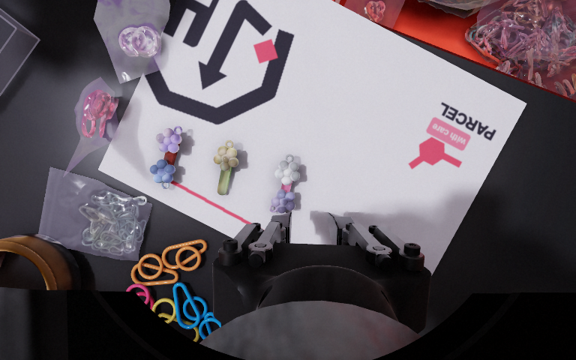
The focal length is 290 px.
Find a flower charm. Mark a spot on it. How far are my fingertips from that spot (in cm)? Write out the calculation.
Where the fingertips would meet: at (309, 216), depth: about 24.0 cm
Flower charm: at (283, 197), depth: about 26.1 cm
Ahead = object depth - fingertip depth = 26.1 - 24.0 = 2.1 cm
Right of the fingertips: about -2.2 cm
Down from the fingertips: about -1.4 cm
Distance = sqrt(ahead^2 + right^2 + down^2) = sqrt(2.1^2 + (-2.2)^2 + (-1.4)^2) = 3.3 cm
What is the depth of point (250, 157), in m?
0.274
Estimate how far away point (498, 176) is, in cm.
27.5
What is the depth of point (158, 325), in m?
0.015
